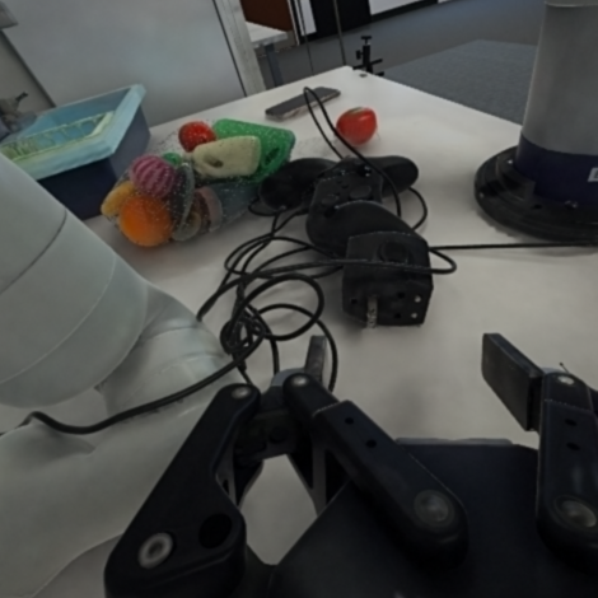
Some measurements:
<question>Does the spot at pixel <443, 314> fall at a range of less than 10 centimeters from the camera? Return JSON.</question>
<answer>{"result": false}</answer>
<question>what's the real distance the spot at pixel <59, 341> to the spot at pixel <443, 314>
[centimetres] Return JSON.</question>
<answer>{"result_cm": 22.3}</answer>
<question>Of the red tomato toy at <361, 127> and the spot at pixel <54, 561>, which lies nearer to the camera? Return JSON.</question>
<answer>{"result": "spot at pixel <54, 561>"}</answer>
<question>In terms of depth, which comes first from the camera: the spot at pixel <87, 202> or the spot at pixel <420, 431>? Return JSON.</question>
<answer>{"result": "spot at pixel <420, 431>"}</answer>
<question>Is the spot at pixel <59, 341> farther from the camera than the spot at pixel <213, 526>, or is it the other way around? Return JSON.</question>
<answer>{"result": "spot at pixel <59, 341>"}</answer>
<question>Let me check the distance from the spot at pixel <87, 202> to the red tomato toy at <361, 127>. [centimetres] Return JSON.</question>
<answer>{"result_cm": 40.9}</answer>
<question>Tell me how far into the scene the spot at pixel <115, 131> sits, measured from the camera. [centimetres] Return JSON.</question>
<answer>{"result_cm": 44.9}</answer>
